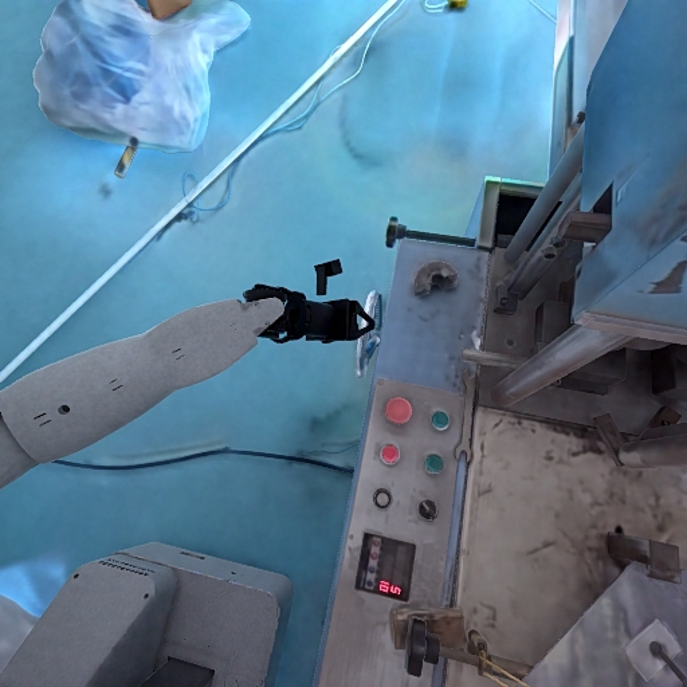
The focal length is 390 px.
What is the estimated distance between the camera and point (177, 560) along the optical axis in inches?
42.81

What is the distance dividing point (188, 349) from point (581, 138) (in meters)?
0.52

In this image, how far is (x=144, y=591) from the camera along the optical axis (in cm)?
91.1

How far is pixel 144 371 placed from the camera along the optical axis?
1.531 ft

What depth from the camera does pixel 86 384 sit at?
0.44m

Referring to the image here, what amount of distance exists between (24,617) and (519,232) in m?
1.64

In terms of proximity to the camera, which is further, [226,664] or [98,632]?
[226,664]

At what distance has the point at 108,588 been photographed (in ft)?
2.99

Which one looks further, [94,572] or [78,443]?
[94,572]

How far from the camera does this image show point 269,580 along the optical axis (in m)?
1.09

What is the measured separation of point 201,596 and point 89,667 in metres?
0.26

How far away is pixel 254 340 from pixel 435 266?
13.23 inches

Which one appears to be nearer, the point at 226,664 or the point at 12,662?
the point at 12,662

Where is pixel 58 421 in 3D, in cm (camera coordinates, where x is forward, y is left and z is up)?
(42.1, 30.4, -8.4)

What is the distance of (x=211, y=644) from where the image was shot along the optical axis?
0.97 metres

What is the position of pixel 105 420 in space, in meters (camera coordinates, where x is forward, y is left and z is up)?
(0.450, 0.271, -0.088)

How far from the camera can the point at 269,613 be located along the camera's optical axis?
3.216 feet

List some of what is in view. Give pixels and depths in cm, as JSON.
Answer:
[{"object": "dark grey half-ring block", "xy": [423, 285], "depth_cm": 66.2}, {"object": "grey wrench", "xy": [471, 385], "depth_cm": 62.8}, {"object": "red stop button", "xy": [401, 409], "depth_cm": 59.4}]
